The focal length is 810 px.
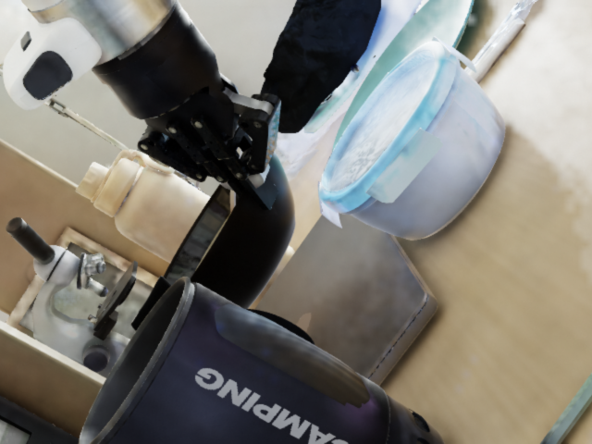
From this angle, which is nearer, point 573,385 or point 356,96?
point 573,385

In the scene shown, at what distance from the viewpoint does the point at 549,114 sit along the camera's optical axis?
584 millimetres

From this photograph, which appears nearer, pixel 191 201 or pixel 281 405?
pixel 281 405

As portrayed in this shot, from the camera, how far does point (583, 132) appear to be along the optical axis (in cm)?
52.7

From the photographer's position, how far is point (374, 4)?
1.168 meters

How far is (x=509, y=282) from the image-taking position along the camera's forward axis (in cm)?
50.3

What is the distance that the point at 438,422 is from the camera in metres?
0.484

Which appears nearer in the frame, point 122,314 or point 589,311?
point 589,311

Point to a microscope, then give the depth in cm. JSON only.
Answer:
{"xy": [73, 334], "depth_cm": 118.4}

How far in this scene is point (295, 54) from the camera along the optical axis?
3.757ft

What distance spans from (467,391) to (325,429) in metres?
0.111

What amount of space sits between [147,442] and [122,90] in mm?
252

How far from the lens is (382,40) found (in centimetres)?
113.9

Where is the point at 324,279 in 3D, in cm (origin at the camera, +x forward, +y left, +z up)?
(76.6, -2.7, -5.5)

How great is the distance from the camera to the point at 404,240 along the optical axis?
0.693 metres

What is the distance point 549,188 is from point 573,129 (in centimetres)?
4.8

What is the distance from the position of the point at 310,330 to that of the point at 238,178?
0.176 metres

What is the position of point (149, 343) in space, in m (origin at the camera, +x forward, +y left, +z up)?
(0.476, 0.086, -0.072)
